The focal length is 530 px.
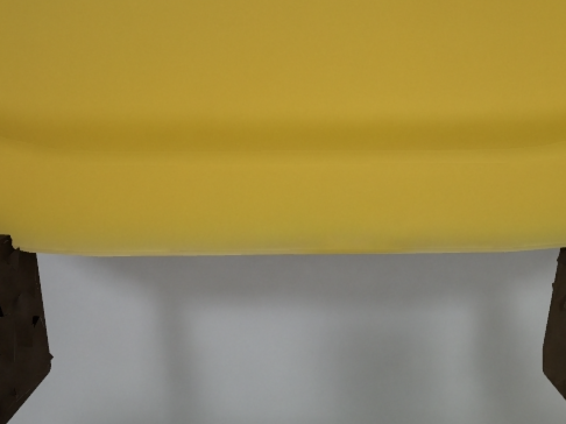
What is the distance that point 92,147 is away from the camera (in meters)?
0.073

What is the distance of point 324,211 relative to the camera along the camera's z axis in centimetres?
7.3

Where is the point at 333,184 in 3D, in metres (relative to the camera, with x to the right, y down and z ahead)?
(0.007, -0.004, 0.072)

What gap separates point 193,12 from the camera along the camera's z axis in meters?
0.068

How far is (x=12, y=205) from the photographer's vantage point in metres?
0.073

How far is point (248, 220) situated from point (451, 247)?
0.094 feet

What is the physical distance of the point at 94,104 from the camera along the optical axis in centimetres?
7.2

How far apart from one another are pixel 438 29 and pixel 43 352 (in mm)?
74

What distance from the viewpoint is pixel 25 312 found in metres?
0.078

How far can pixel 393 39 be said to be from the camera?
0.068 m

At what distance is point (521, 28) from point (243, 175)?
0.041m

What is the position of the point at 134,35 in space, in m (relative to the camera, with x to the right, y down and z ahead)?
(-0.019, -0.022, 0.069)

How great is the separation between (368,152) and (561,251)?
0.111 feet

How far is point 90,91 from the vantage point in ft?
0.233

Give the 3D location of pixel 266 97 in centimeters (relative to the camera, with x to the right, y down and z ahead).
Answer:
(-0.2, -1.5, 7.1)

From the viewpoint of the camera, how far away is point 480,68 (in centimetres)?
6.9
